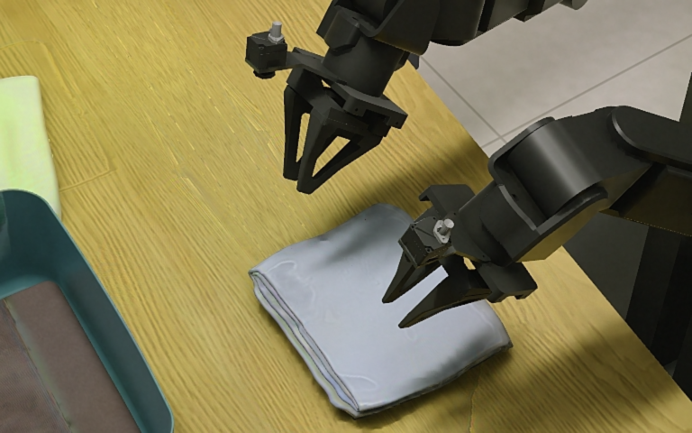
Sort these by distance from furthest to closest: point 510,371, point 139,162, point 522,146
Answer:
point 139,162, point 510,371, point 522,146

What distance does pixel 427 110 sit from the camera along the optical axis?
1603 mm

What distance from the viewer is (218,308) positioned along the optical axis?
1.452 metres

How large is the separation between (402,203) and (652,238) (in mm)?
427

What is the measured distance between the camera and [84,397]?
1.349 m

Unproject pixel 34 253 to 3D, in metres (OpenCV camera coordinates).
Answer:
(-0.274, 0.033, 1.432)

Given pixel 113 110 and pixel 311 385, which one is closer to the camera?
pixel 311 385

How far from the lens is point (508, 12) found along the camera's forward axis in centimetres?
142.4

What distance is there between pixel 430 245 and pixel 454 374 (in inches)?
10.63

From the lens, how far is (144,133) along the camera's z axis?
158.0 cm

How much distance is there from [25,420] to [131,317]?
0.151m

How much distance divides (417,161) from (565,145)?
0.386 m

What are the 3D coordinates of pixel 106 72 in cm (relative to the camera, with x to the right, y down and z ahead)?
(-24.0, -14.4, 163.0)

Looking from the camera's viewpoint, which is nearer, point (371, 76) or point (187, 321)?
point (371, 76)

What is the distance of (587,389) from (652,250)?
0.479 m

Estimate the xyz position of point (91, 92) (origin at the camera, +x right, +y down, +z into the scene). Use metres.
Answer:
(-0.252, -0.123, 1.613)

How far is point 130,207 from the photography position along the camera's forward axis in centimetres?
152.2

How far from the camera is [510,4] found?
1.419 metres

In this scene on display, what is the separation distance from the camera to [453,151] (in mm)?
1571

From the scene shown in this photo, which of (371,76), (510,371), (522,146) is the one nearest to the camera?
(522,146)

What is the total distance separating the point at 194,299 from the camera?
1.458m

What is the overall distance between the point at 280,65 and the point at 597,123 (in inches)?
10.08
